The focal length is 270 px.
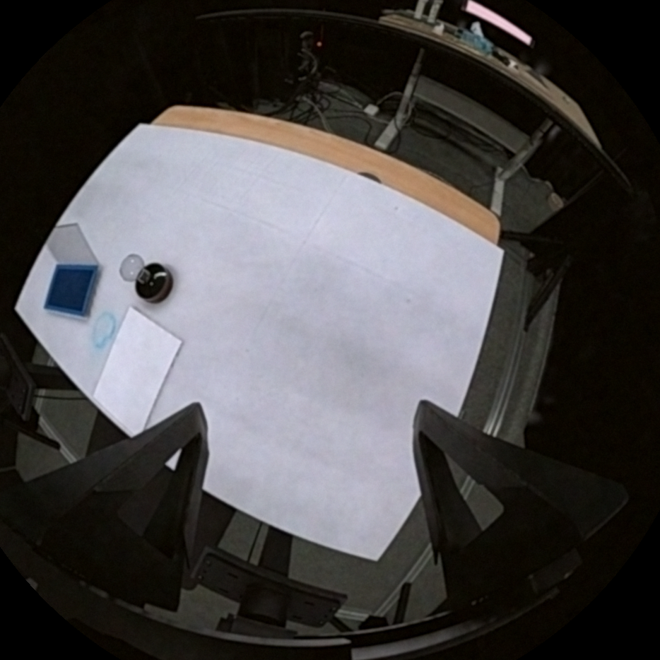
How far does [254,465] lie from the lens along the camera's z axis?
0.277m

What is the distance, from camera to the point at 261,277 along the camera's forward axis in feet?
1.056

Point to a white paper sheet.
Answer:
(143, 369)

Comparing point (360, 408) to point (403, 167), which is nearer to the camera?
point (360, 408)

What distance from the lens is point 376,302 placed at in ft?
1.069

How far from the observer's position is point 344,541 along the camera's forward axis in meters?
0.263

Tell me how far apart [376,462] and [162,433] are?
278 mm

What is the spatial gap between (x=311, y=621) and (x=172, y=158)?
0.786 m

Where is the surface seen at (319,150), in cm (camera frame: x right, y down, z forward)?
(-1.6, -31.4, 39.4)

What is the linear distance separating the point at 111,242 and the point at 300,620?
649 mm

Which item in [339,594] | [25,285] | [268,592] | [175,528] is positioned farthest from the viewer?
[25,285]

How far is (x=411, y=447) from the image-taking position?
0.962 feet

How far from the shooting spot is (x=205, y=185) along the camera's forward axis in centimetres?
34.5

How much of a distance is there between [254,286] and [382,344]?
17.3 centimetres

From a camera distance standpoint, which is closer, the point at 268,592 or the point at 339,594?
the point at 268,592

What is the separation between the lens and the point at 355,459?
0.287 meters

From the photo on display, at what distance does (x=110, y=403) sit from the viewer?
271 mm

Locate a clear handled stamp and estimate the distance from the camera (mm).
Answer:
[149, 282], 280 mm

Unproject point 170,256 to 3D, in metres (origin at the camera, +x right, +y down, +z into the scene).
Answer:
(-0.223, -0.103, 0.319)
